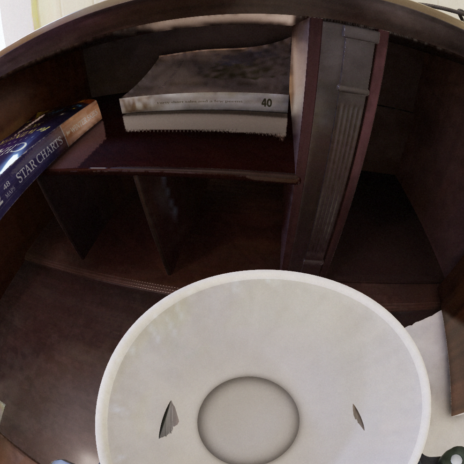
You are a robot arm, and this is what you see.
* **Up/down to aim the jaws at the cable (camera frame):** up
* **the dark blue book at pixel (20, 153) distance from fingertips (inches):** 9.6
* **the cable side-to-side offset from the jaws (inches; count right as positive):** 6.5
* **gripper advance to level with the cable (inches):** 3.1
